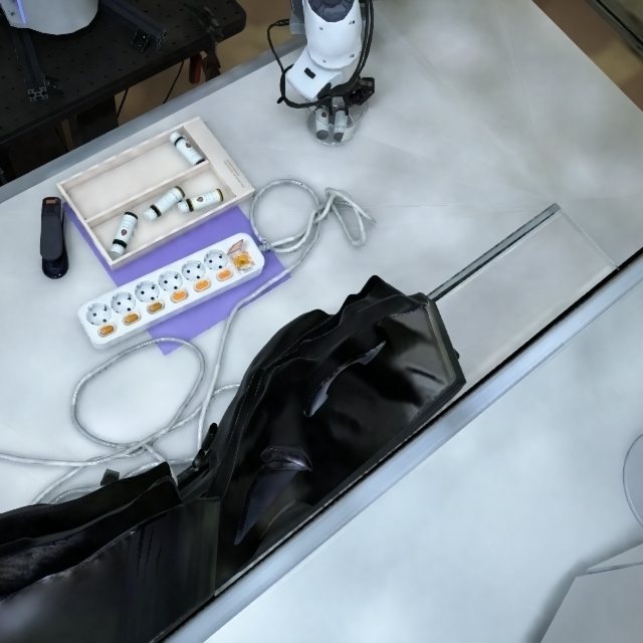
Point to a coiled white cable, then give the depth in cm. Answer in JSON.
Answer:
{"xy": [247, 298], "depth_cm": 128.9}

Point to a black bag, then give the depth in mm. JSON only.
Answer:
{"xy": [299, 418], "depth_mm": 884}

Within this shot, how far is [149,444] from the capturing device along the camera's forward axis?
1164mm

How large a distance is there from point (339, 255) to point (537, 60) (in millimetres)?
662

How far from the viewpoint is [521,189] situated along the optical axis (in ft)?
4.86

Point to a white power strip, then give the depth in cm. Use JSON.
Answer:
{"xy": [109, 326], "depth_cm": 119.7}

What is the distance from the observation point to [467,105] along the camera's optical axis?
1.54 meters

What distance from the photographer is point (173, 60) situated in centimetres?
145.0

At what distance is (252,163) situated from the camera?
55.22 inches

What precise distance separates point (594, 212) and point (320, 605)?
2.978ft

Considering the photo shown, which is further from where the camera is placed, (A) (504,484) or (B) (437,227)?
(B) (437,227)

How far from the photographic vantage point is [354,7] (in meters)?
1.10

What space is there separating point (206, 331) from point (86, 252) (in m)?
0.24

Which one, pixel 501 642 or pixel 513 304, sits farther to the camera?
pixel 513 304

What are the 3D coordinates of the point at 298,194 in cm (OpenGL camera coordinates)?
(-4.2, 23.4, -139.4)

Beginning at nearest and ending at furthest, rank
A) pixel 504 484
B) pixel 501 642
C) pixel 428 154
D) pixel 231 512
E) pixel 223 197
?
1. pixel 231 512
2. pixel 501 642
3. pixel 504 484
4. pixel 223 197
5. pixel 428 154

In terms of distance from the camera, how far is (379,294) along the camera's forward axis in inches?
39.80

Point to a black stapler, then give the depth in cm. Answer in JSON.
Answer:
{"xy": [55, 223], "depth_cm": 123.0}

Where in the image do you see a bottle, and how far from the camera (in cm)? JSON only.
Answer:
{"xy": [126, 233], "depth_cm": 127.7}

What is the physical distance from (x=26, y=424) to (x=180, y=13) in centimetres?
83.5

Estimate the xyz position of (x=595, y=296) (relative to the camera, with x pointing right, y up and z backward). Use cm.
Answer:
(33.9, 3.0, -93.5)

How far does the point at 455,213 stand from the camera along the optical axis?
143.4 cm
